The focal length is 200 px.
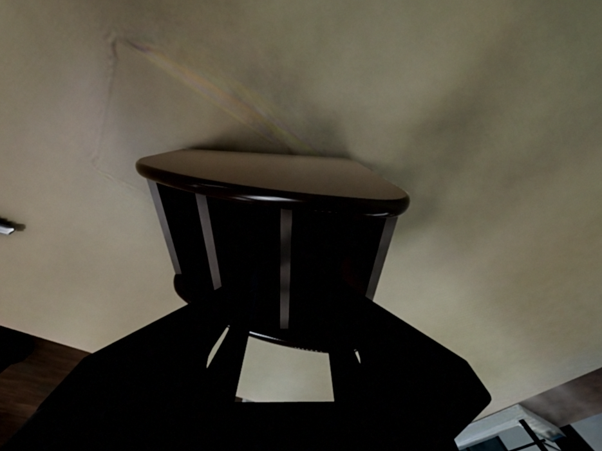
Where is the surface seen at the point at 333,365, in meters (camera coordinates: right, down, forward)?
(0.014, 0.060, 0.085)

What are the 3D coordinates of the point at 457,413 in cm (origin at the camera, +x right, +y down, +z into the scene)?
(3.3, 4.0, 4.1)

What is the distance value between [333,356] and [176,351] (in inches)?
2.64

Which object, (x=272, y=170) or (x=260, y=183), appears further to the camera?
(x=272, y=170)

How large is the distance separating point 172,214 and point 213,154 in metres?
0.057

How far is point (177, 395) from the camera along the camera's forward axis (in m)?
0.041

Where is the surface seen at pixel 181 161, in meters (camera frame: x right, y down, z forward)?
(-0.076, -0.041, 0.130)

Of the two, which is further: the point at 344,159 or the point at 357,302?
the point at 344,159

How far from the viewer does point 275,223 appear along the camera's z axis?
21.3cm

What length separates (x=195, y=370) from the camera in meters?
0.048

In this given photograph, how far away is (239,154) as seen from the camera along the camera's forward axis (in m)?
0.171

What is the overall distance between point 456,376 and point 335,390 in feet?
0.193

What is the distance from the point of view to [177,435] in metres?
0.031

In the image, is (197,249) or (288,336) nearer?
(288,336)

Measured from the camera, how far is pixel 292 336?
126 mm

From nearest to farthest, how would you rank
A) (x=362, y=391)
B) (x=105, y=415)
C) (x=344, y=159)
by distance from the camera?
(x=105, y=415) < (x=362, y=391) < (x=344, y=159)

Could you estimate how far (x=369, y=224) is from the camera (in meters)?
0.115

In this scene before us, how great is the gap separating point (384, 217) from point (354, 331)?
46 millimetres

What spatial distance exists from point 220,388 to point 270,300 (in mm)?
76

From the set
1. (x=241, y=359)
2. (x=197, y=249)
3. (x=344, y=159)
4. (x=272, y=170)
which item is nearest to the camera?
(x=241, y=359)

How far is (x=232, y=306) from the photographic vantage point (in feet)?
0.237

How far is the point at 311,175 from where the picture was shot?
0.113 meters

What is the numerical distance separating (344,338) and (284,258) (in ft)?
0.157
